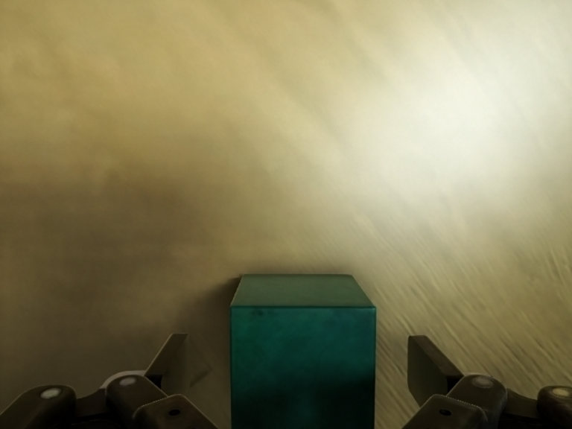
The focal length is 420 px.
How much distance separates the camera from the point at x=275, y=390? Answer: 14.3 centimetres
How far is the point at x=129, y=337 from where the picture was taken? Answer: 19.4 centimetres
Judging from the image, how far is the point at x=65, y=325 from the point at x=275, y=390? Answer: 11.1 centimetres
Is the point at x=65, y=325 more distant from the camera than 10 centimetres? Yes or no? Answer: Yes
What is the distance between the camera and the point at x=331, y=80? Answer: 18.4 centimetres
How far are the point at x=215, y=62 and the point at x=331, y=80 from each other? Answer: 5.1 centimetres
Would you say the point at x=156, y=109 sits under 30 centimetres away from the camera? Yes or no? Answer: Yes
